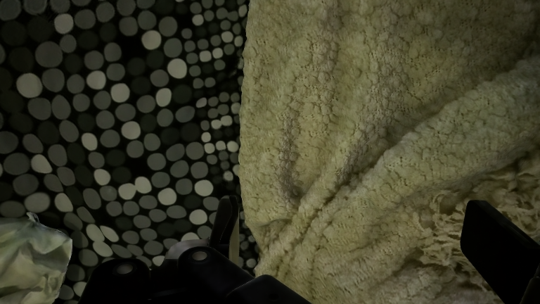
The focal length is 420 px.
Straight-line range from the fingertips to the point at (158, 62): 35.4cm.
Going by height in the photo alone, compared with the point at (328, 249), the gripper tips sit higher.
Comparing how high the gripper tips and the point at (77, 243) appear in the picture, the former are higher.
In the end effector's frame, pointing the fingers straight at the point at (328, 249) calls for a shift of 3.5cm to the right and 17.0cm down.
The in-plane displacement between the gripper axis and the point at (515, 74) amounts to 19.1cm to the right and 2.3cm up.
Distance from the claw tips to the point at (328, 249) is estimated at 29.9cm.
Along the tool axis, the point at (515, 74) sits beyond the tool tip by 21.8cm.
